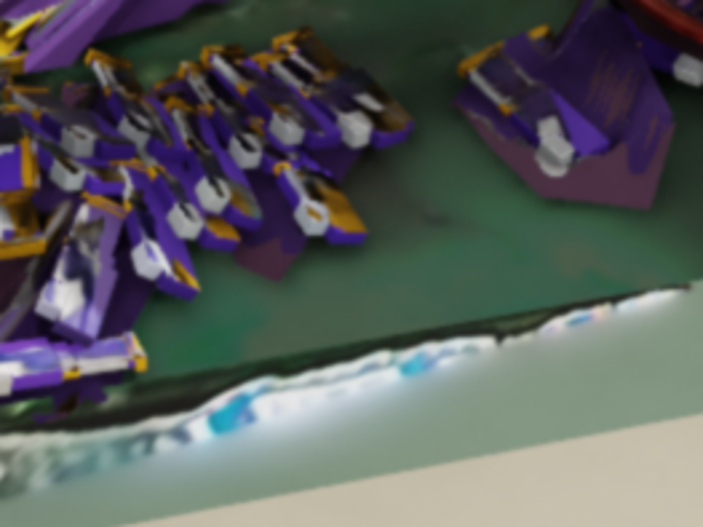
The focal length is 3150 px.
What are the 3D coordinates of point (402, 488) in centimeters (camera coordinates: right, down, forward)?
(3.5, 15.6, 218.5)

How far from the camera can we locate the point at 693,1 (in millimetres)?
2450

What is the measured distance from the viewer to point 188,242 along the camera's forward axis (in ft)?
7.646

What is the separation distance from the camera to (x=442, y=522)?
2.167m

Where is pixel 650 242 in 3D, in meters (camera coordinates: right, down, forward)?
(0.226, -0.016, 2.373)

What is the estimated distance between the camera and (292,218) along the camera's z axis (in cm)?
233.8

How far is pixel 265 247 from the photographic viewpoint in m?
2.318

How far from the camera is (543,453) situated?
2.217 metres

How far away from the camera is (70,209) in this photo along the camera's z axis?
7.529ft

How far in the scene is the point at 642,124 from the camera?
241.1 centimetres

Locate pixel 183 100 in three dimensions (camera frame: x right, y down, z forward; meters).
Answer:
(-0.127, -0.124, 2.399)

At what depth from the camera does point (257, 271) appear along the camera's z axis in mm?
2312

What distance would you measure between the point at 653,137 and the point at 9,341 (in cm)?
52.3
